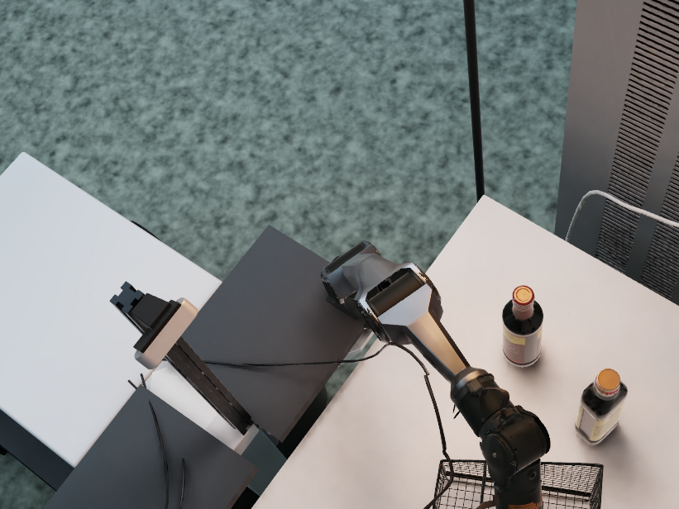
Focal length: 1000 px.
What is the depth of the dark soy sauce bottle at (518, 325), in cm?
151.3
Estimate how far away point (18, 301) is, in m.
1.810
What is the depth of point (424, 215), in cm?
263.9
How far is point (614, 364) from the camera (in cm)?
163.3
